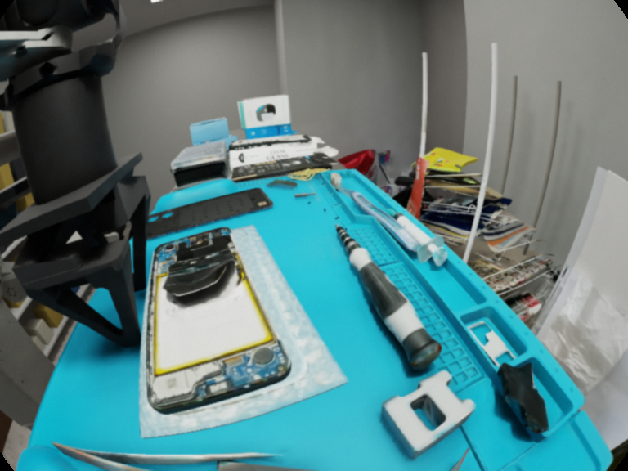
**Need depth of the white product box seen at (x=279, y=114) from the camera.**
60.6 centimetres.

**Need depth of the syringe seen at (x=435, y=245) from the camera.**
19.0 centimetres.

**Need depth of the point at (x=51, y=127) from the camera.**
6.8 centimetres.

